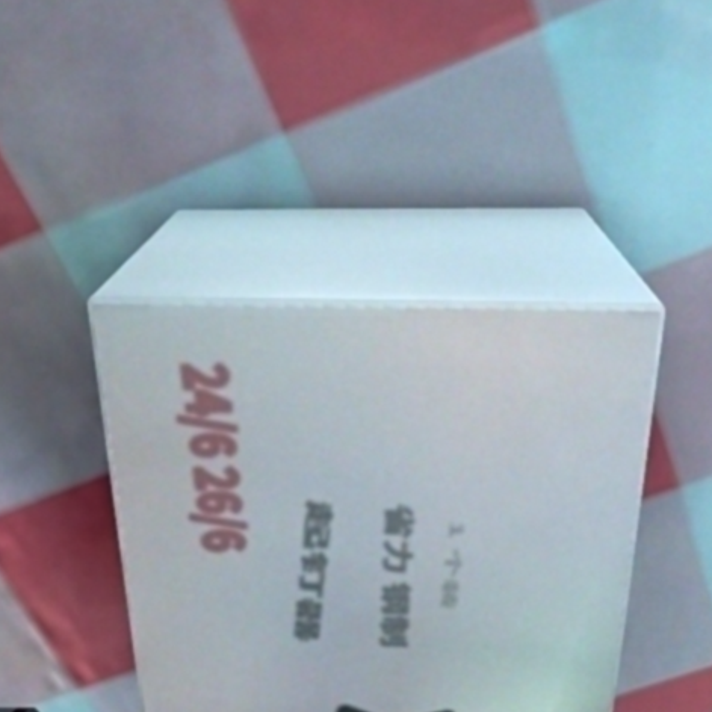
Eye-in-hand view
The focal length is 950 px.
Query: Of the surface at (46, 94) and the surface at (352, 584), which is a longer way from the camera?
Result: surface at (46, 94)
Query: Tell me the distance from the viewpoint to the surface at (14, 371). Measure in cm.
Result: 15.9
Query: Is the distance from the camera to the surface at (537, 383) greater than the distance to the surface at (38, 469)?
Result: no
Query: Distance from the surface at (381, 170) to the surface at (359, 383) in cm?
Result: 5.0
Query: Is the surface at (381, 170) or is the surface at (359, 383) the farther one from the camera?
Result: surface at (381, 170)
